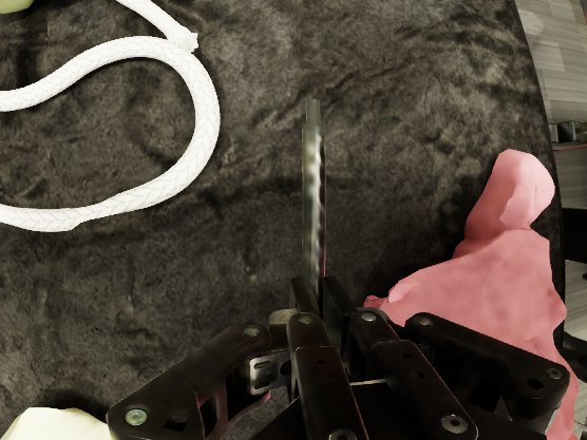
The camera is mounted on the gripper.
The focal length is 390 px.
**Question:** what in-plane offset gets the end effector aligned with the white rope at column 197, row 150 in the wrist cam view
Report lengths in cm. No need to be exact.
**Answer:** Left: 5 cm, up: 6 cm.

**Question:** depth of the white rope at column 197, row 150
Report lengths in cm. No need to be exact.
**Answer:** 20 cm.

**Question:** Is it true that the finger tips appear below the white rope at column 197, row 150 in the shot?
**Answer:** Yes.

